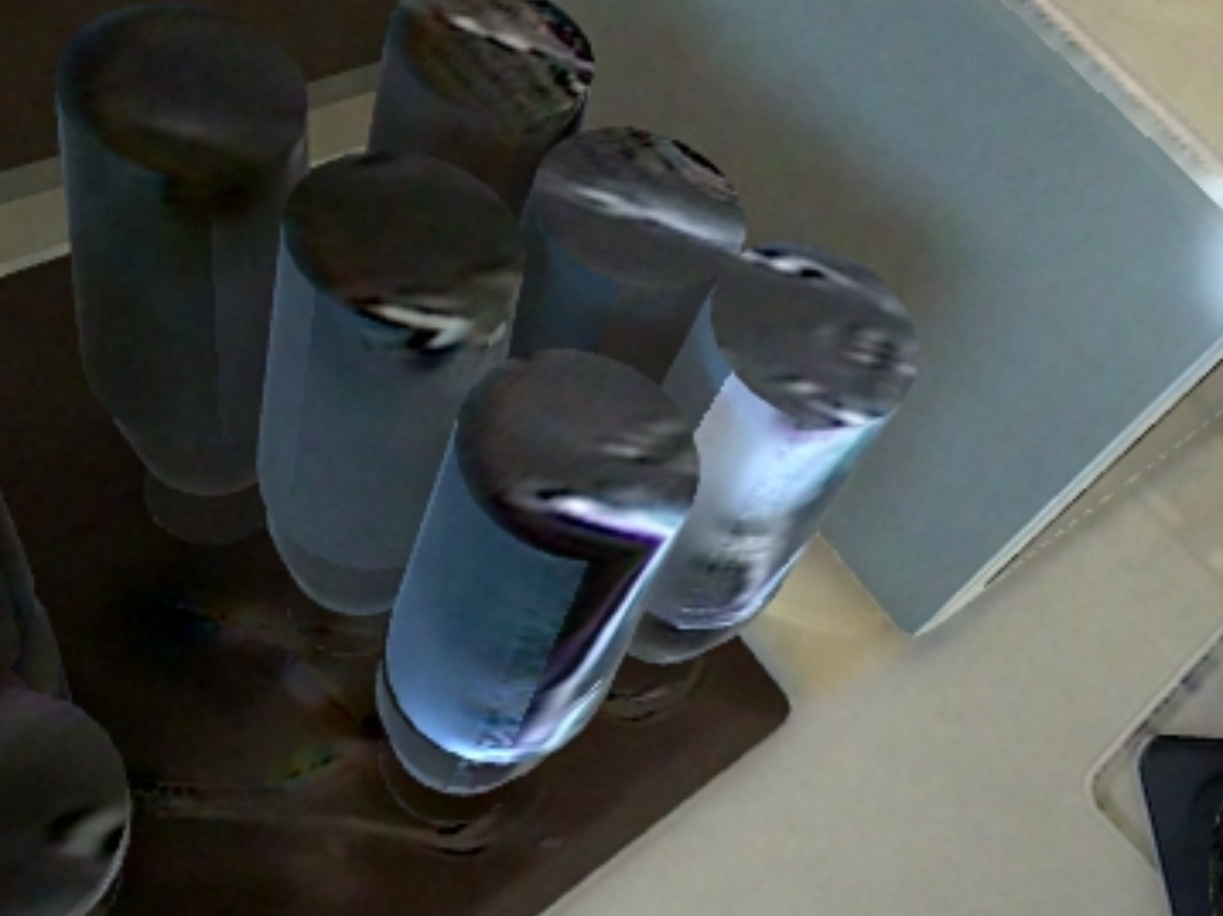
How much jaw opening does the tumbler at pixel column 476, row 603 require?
That'd be about 0.058 m.
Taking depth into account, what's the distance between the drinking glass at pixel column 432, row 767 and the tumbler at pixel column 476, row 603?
roughly 0.099 m
